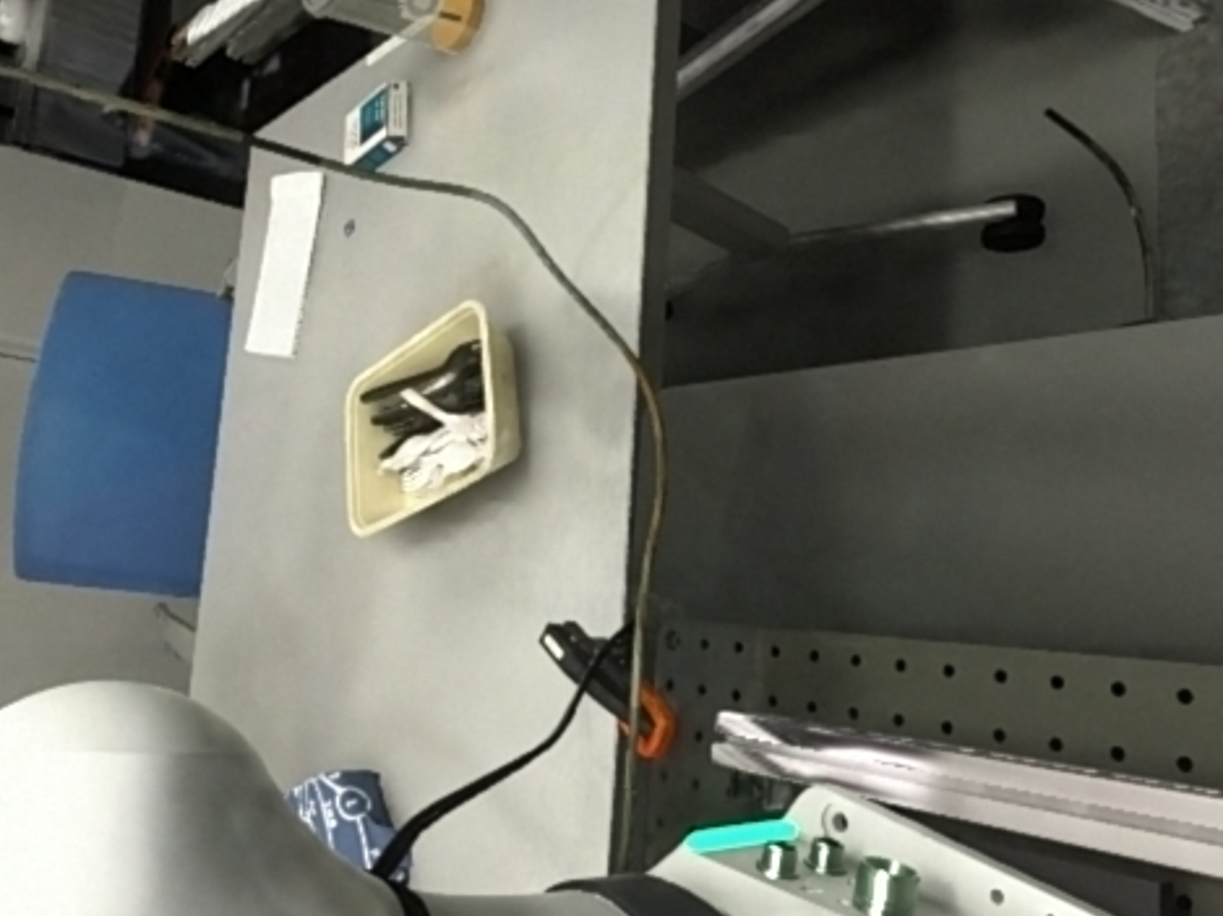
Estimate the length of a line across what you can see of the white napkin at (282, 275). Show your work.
Real size ≈ 21.6 cm
Edges: (269, 354), (300, 172)
Size in the image = √((300 - 269)² + (354 - 172)²) = 185 px
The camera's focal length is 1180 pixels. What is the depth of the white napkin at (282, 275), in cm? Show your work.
Depth = focal length · real size / size in the image = 1180 · 21.6 / 185 = 137.8 cm
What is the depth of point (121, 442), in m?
1.68
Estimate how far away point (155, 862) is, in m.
0.32
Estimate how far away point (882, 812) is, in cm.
51.4
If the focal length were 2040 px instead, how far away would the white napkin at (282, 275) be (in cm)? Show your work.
Depth = focal length · real size / size in the image = 2040 · 21.6 / 185 = 238.2 cm
